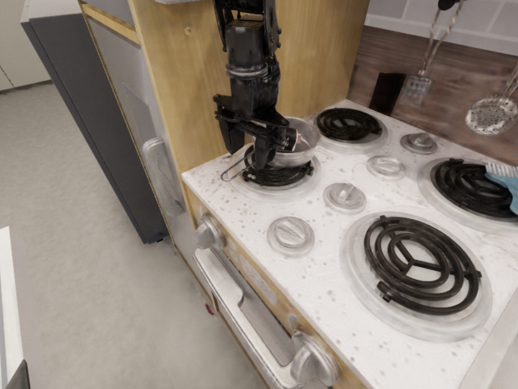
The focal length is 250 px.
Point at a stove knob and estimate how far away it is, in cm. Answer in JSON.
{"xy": [288, 234], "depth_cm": 27.3}
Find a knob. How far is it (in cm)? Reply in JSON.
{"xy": [317, 362], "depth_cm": 23.3}
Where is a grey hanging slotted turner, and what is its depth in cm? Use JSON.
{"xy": [404, 102], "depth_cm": 39.5}
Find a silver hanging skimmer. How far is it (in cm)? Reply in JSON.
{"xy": [497, 98], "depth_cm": 30.9}
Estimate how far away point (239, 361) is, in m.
0.720
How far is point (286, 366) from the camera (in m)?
0.306
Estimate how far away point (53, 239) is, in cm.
103.4
